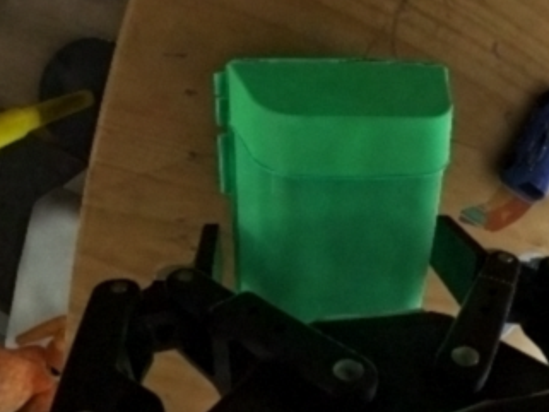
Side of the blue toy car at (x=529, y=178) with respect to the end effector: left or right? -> right
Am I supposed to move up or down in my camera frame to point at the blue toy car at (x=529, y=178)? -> up
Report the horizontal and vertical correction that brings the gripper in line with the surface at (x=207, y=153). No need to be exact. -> left 5 cm, then up 2 cm
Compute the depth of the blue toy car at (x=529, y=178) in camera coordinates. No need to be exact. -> 19 cm
